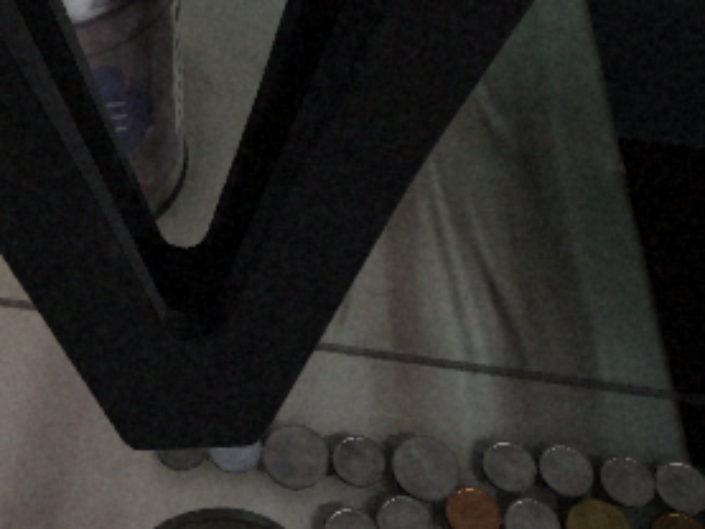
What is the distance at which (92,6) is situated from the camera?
0.222 m

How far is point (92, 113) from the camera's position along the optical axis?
7.8cm

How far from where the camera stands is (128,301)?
0.065 meters

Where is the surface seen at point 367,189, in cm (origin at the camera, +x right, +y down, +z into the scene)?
(0.0, -0.6, 6.5)

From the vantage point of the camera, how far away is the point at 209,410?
0.074 meters

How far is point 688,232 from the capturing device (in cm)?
138.3

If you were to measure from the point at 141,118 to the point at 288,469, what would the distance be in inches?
5.36

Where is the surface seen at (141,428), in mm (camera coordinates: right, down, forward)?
(-21, 16, 74)

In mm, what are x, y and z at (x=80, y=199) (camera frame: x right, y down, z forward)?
(-22, -5, 59)

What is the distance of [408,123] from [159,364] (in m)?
0.031

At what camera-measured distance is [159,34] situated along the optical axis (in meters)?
0.255

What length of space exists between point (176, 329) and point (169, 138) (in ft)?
0.799

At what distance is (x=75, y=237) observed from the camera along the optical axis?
0.200 ft

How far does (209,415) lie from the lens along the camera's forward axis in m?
0.075

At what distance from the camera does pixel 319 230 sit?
6.6 centimetres
